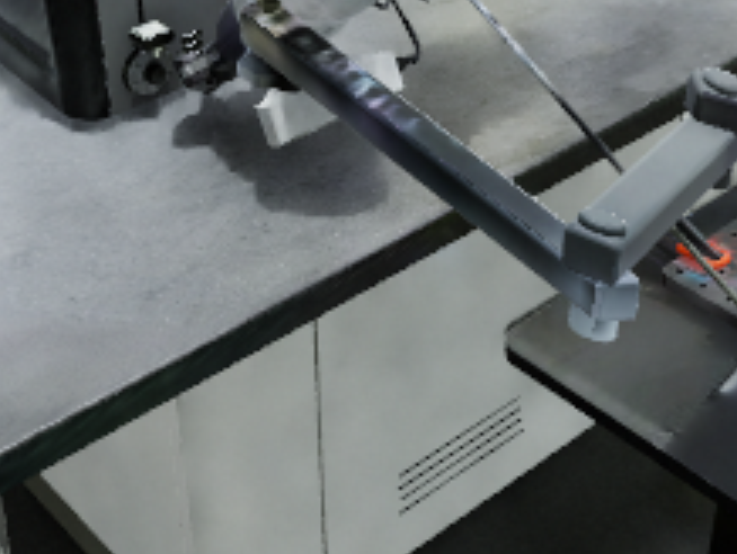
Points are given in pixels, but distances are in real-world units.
the point at (674,396) to the point at (197,136) straight line:
484mm.
foreground pick, the point at (735,532) vs the point at (674,396):
The point at (674,396).
the point at (366,130) / the point at (735,532) distance:
873mm.
